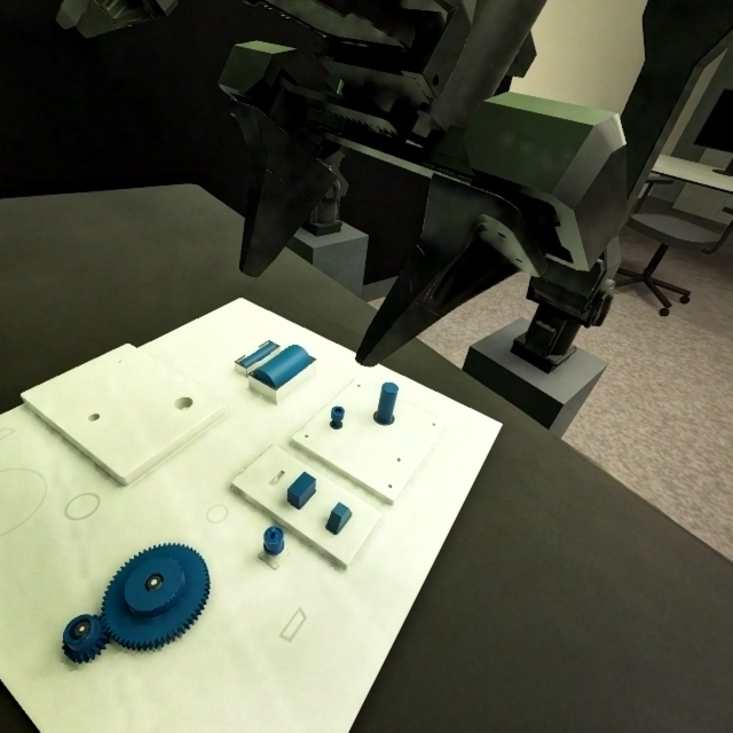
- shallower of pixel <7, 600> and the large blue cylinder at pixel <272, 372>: pixel <7, 600>
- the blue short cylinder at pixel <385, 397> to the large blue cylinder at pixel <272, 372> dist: 12 cm
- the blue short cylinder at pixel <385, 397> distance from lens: 38 cm
